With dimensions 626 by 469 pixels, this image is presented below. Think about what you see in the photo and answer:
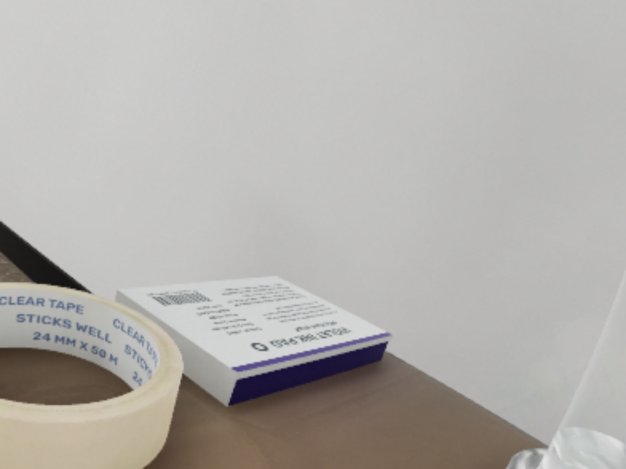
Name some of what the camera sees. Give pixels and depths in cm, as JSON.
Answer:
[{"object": "tape roll", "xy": [5, 447], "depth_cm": 10.8}]

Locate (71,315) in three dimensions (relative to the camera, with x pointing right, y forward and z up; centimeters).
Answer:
(-9.0, 18.8, -2.9)

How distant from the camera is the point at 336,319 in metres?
0.280

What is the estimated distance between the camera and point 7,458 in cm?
10.9

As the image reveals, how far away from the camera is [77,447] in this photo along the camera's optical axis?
0.385 ft

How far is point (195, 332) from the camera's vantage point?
8.33 inches

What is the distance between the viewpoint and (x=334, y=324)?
0.272m

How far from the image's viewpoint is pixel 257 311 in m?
0.257

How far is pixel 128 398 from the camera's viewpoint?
13.3 centimetres

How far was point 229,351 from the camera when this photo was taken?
20.4cm

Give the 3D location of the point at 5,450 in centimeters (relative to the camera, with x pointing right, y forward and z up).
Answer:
(-7.3, 10.9, -5.1)
